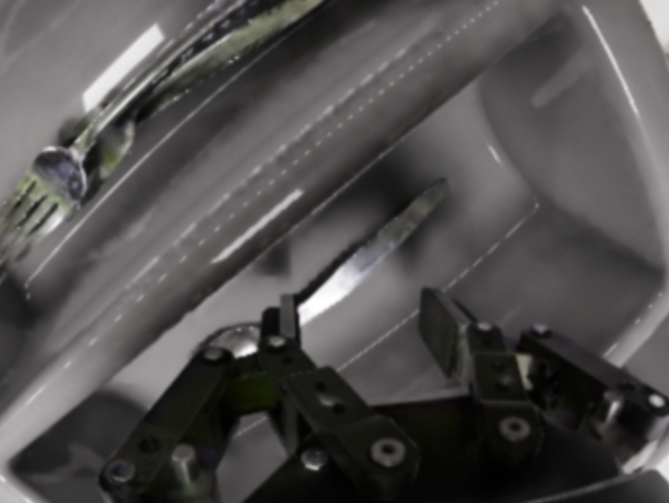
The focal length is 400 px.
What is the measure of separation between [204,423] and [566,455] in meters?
0.082

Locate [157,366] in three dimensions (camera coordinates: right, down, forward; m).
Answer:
(-0.093, 0.063, 0.194)

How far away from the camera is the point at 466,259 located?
19.3 cm

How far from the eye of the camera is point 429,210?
190mm

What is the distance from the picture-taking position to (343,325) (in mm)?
201

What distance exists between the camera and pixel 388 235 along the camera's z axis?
0.615 feet

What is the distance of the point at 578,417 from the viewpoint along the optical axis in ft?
0.312

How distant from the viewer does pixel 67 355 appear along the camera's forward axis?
92 millimetres

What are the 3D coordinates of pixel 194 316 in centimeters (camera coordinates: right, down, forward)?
(-6.6, 3.1, 18.1)

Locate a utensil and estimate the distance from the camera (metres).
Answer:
[204,61], 0.146 metres

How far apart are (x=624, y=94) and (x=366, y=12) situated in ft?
0.358

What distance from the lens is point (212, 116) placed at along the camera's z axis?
0.522 feet

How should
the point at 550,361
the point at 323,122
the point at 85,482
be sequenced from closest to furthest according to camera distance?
the point at 323,122 < the point at 550,361 < the point at 85,482

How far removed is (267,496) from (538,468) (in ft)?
0.174

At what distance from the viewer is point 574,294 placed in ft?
0.493

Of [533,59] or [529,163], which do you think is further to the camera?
[529,163]

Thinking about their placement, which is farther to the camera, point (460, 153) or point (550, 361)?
point (460, 153)

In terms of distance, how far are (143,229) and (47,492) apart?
0.413 feet
